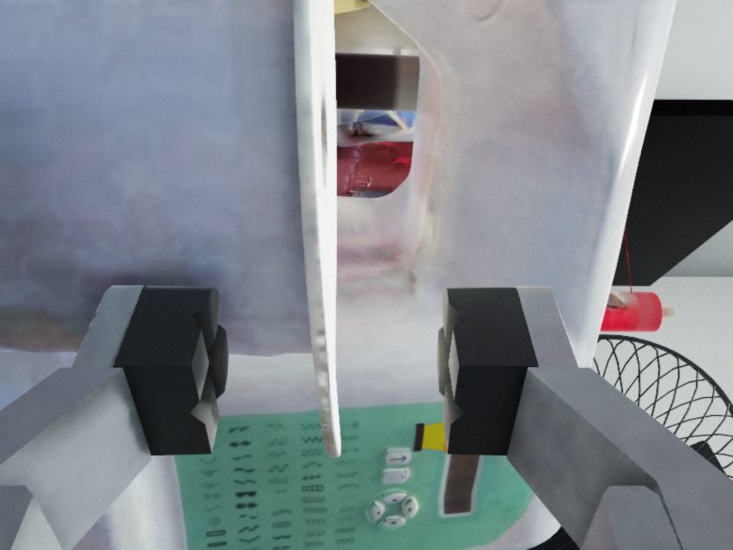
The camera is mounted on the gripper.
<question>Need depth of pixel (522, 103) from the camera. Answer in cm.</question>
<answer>Close to 25.8 centimeters.</answer>
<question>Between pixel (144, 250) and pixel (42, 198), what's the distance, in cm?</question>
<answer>That's roughly 1.6 centimeters.</answer>
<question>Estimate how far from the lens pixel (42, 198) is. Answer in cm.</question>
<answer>Somewhere near 9.7 centimeters.</answer>
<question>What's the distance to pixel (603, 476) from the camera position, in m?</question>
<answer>Roughly 0.074 meters.</answer>
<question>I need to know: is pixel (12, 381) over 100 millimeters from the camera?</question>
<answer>yes</answer>
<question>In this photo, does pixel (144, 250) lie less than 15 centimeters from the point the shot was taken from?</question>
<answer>yes</answer>
